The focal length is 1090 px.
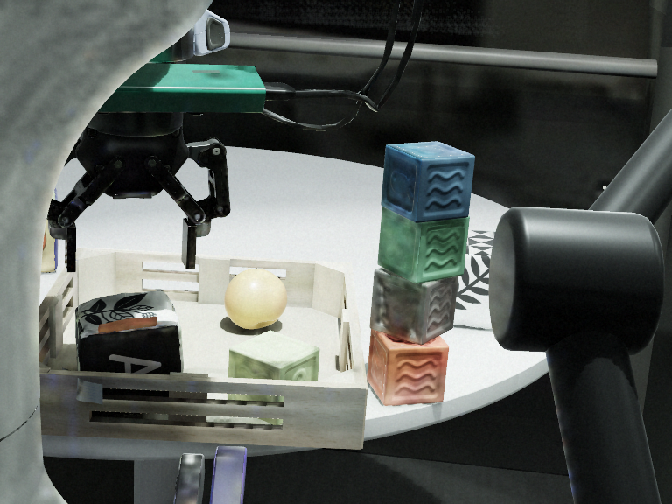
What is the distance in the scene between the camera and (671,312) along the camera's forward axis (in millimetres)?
1922

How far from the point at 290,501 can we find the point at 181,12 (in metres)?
1.81

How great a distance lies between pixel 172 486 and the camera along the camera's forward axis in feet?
4.50

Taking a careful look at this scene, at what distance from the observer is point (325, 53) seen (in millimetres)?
2151

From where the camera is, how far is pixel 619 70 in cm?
210.7

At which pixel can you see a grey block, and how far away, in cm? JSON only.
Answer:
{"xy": [398, 299], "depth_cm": 90.8}

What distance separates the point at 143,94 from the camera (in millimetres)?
709

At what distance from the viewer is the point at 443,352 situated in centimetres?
91.0

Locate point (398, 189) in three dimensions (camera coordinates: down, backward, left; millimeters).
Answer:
(-51, -880, -51)

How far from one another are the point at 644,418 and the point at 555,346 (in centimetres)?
176.4

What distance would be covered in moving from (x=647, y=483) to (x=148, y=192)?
0.58 metres

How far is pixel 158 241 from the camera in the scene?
1285 mm

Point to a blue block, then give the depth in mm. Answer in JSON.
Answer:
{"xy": [416, 178], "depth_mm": 856}

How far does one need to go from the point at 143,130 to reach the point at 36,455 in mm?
381

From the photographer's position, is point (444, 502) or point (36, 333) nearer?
point (36, 333)

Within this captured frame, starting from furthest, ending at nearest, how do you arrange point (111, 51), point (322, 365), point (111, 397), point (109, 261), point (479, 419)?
point (479, 419) → point (109, 261) → point (322, 365) → point (111, 397) → point (111, 51)

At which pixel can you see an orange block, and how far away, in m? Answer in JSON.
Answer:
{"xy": [401, 370], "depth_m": 0.906}

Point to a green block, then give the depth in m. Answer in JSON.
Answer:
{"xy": [416, 247], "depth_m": 0.879}

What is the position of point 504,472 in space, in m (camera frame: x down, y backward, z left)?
(0.455, -2.245, -0.347)

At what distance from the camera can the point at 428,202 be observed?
865mm

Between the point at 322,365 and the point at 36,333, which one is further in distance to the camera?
the point at 322,365
